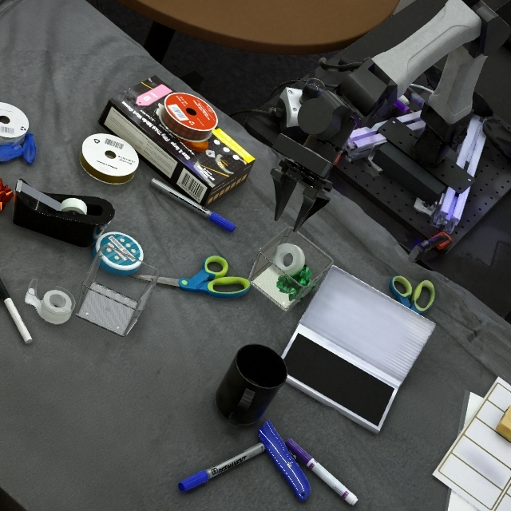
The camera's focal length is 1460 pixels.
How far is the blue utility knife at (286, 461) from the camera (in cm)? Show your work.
Real size ≈ 13.0 cm
Edges: (262, 425), (308, 494)
Size in pixels = √((308 - 262)² + (494 - 425)²) = 83 px
Distance from the camera = focal length · real size / size in pixels = 1460 · 13.0 / 83 = 228.7 cm
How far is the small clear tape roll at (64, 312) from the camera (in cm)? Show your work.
Real size ≈ 7.5 cm
Edges: (25, 294), (72, 311)
Size in pixels = √((72 - 25)² + (311 - 294)²) = 50 px
Distance from the camera = focal length · real size / size in pixels = 1460 · 7.5 / 50 = 219.0 cm
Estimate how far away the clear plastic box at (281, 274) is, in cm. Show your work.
Real size ≈ 11.9 cm
Edges: (265, 295), (309, 240)
Size in pixels = √((309 - 265)² + (295 - 240)²) = 70 px
Distance from the camera = focal length · real size / size in pixels = 1460 · 11.9 / 70 = 248.2 cm
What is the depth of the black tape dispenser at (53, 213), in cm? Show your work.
Real size ≈ 14.8 cm
Edges: (13, 203), (106, 226)
Size in pixels = √((106 - 13)² + (226 - 203)²) = 96 px
Distance from the camera = focal length · real size / size in pixels = 1460 · 14.8 / 96 = 225.1 cm
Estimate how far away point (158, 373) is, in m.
2.20
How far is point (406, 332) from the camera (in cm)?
236.0
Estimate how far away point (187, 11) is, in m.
2.88
